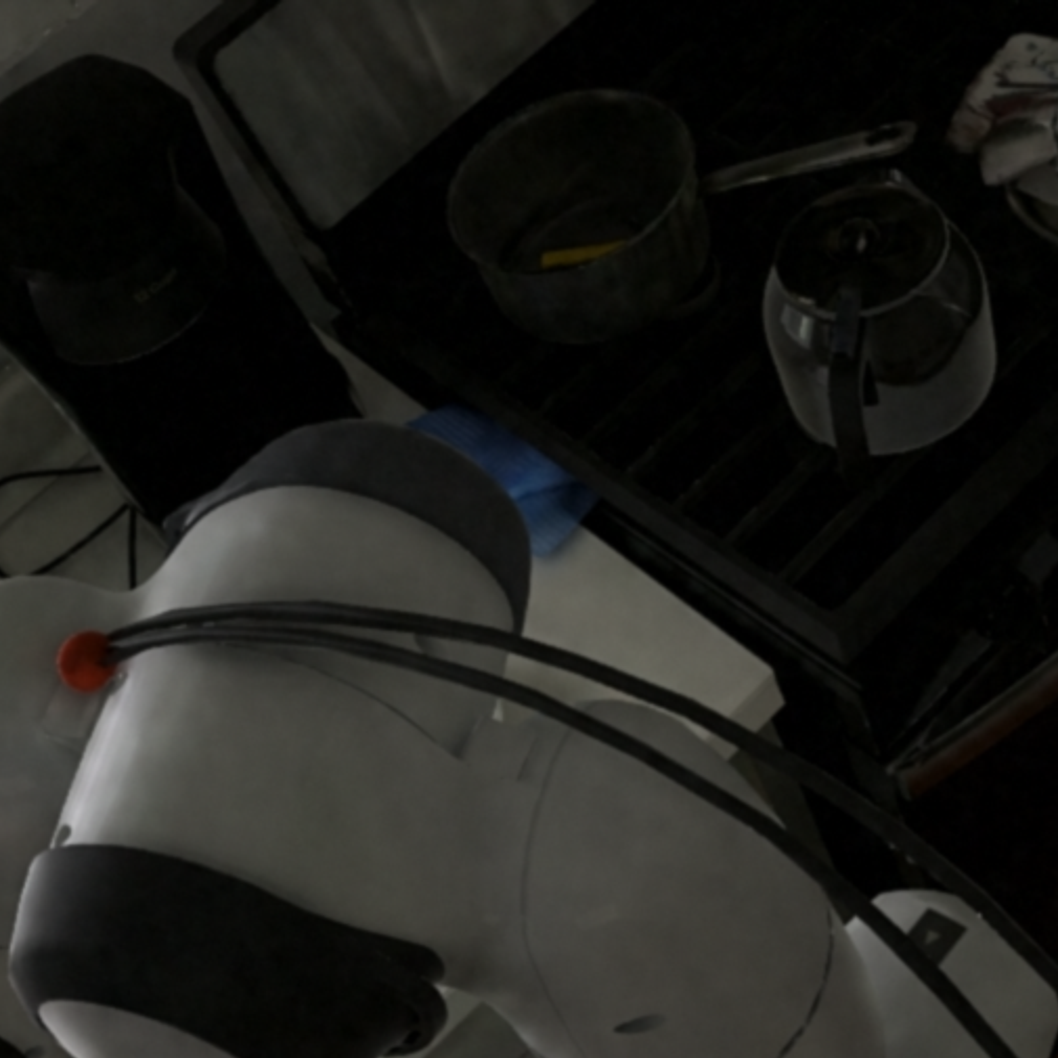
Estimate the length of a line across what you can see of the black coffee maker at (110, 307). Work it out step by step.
Actual size ~ 18.8 cm
Edge pixels: (21, 368), (245, 218)
Size in pixels = sqrt((245 - 21)**2 + (368 - 218)**2) = 270 px
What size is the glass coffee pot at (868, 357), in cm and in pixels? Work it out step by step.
Actual size ~ 17.7 cm
Edge pixels: (800, 211), (953, 430)
Size in pixels = sqrt((953 - 800)**2 + (430 - 211)**2) = 267 px
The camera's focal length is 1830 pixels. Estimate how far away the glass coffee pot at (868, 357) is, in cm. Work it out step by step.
Distance from the camera = focal length * actual size / size in pixels = 1830 * 17.7 / 267 = 121.3 cm
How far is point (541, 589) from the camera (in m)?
1.30
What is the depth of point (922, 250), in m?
1.15
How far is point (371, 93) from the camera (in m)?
1.39
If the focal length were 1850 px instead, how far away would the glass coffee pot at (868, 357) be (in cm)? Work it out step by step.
Distance from the camera = focal length * actual size / size in pixels = 1850 * 17.7 / 267 = 122.6 cm
